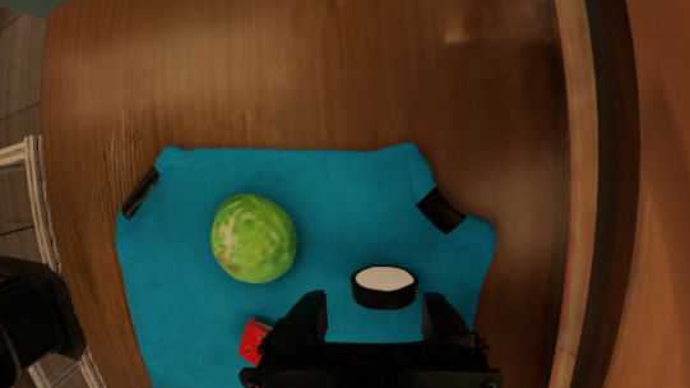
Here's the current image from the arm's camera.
Query: Operator check: the light green cabbage at x=278, y=238 left or right of TCP?
Result: It's left for the light green cabbage at x=278, y=238.
Query: How far would my fingertips travel in a straight line to get to the point at x=498, y=107?
Result: Estimated at 15.3 cm.
Query: Move the end effector until it points at the point at x=313, y=104 — how far in each direction, sideways and vertical?
Result: Roughly 4.0 cm to the left and 11.6 cm up.
Query: Lateral offset direction of the point at x=492, y=299 relative to the TCP: left or right?
Result: It's right for the point at x=492, y=299.
Query: From the tips of the fingers, how far forward along the approach axis is the light green cabbage at x=278, y=238?
Result: It's 3.3 cm.
Query: remaining gripper advance to the point at x=492, y=299?
Result: The point at x=492, y=299: 5.7 cm.
Query: What is the depth gap between the gripper fingertips and the point at x=313, y=104, along the approach direction only?
Result: 5.5 cm or so.
